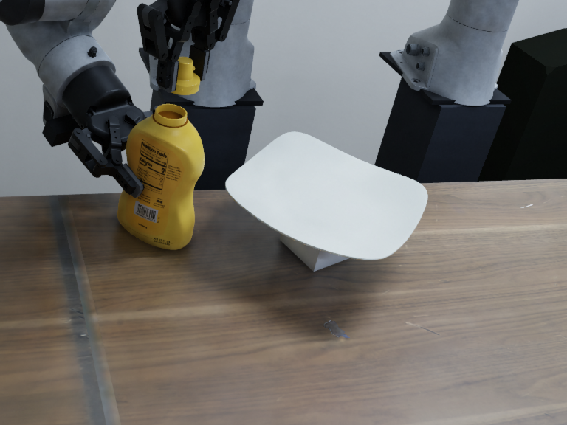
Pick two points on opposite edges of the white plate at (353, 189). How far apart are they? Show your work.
Physical span ≈ 21.2 cm
Opposite edges: (245, 163), (411, 234)
Span in the image = √((411 - 245)² + (234 - 163)²) = 181 px
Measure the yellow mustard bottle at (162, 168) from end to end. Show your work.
Physical span ≈ 17.1 cm
Opposite edges: (150, 244), (173, 104)
Span in the image = √((173 - 150)² + (244 - 104)²) = 142 px
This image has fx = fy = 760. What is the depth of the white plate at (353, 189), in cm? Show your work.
Depth = focal length × physical span / span in the image = 760 × 21.2 / 181 = 89.0 cm
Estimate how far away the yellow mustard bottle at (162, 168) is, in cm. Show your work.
Depth = focal length × physical span / span in the image = 760 × 17.1 / 142 = 91.5 cm
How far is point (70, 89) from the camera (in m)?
0.929
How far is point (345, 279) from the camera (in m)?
0.899
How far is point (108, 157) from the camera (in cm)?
90.1
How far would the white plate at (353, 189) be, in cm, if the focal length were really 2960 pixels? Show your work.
Depth = focal length × physical span / span in the image = 2960 × 21.2 / 181 = 346.7 cm
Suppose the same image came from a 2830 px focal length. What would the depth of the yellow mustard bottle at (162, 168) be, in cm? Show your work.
Depth = focal length × physical span / span in the image = 2830 × 17.1 / 142 = 340.8 cm
